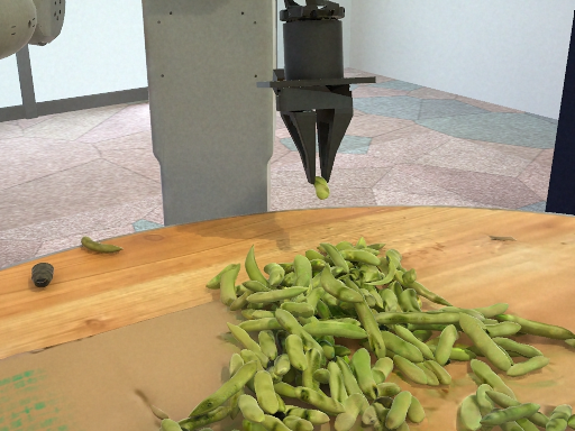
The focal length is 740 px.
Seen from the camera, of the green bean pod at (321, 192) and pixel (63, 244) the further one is pixel (63, 244).
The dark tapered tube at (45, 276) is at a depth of 67.2 cm.
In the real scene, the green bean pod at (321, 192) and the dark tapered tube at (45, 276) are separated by 26.7 cm, point to point.
